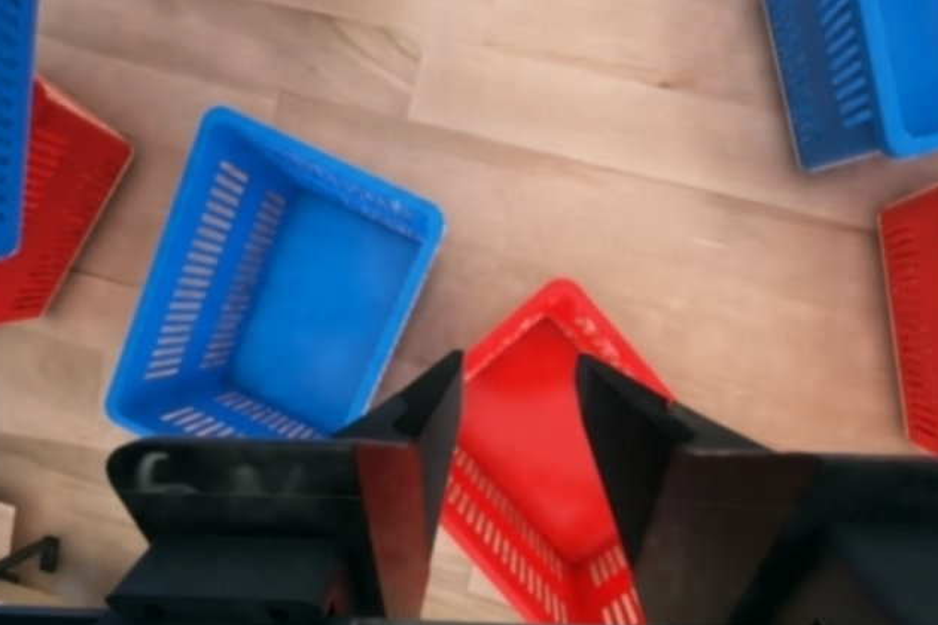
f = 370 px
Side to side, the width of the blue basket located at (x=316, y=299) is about 0.12 meters.
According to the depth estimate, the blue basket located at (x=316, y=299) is 0.22 meters from the camera.
